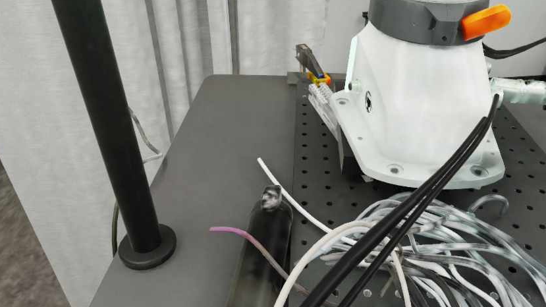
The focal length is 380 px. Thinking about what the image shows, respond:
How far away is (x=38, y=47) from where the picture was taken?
0.807 meters

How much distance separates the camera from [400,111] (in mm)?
344

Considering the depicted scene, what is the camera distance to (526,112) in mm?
556

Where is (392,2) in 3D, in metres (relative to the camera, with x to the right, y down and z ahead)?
(0.115, -0.145, 0.359)

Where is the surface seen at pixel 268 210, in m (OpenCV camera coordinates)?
(-0.004, 0.052, 0.352)

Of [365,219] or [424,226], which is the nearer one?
[424,226]

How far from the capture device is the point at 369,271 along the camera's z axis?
0.533 ft

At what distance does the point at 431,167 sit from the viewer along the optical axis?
357 millimetres

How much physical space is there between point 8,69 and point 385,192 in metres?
0.850

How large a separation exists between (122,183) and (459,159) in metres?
0.245

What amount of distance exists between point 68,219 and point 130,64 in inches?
21.45

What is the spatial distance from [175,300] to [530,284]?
294mm

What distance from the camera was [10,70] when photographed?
85.8 cm

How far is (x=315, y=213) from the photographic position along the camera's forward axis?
381 millimetres

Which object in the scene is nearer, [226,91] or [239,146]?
[239,146]

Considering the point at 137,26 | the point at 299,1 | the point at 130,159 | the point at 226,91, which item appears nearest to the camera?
the point at 130,159

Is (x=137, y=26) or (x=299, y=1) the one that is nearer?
(x=137, y=26)

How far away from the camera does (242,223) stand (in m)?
0.395

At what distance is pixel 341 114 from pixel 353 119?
0.052 ft

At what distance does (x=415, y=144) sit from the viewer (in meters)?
0.350

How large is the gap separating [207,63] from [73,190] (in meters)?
0.476

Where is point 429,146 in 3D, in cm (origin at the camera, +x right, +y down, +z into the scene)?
(14.5, -0.6, 34.7)

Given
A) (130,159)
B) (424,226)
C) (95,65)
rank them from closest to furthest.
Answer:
(95,65), (130,159), (424,226)
